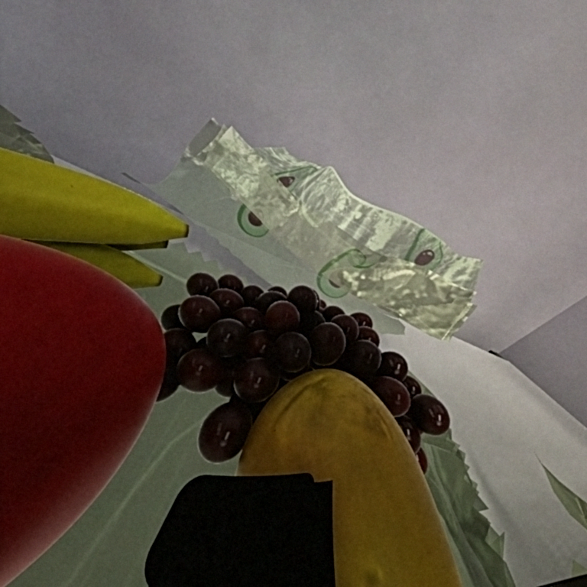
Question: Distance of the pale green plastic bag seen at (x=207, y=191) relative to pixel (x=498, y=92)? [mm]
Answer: 370 millimeters.

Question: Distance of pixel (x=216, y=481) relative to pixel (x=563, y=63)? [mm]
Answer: 483 millimeters.

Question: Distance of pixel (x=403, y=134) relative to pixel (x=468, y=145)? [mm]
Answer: 97 millimeters.

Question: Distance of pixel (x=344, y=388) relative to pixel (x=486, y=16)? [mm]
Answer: 398 millimeters.

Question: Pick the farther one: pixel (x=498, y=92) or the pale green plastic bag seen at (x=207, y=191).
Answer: Pixel (x=498, y=92).

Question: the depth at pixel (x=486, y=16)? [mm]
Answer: 209 millimeters.

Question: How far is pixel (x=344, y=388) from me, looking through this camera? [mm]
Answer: 72 millimeters.

